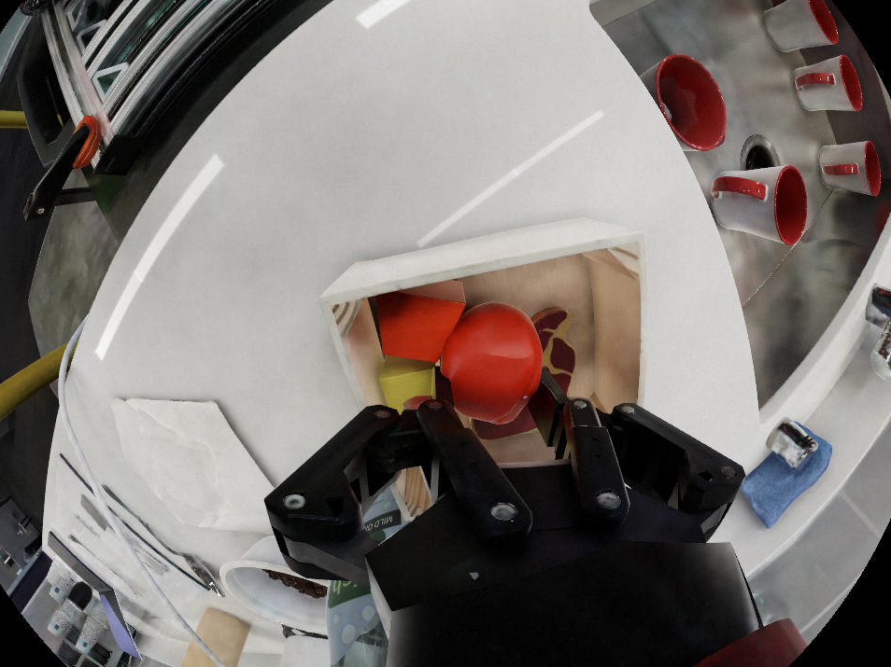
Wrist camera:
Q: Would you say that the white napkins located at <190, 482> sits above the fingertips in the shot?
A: No
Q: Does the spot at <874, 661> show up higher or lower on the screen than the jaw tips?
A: Lower
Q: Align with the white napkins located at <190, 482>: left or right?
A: Left
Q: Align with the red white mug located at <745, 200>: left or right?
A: Right
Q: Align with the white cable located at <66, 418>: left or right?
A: Left
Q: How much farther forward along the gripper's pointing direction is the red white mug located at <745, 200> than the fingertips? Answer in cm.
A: 13.4 centimetres
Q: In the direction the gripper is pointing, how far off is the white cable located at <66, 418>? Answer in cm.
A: 1.3 centimetres
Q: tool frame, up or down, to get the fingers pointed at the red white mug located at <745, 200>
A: Up
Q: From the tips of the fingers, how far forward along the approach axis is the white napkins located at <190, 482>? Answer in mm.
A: 43 millimetres
